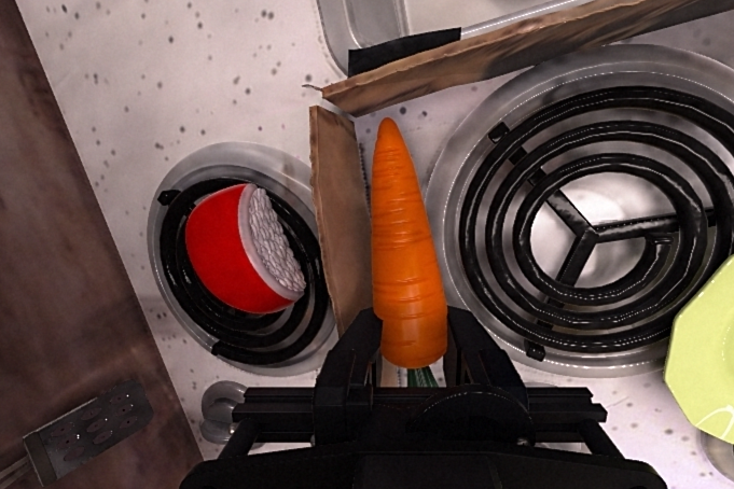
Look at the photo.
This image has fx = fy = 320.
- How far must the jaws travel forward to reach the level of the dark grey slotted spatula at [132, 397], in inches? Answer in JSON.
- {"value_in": 1.3}
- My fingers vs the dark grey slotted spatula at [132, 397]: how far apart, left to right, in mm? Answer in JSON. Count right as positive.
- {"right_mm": -151}
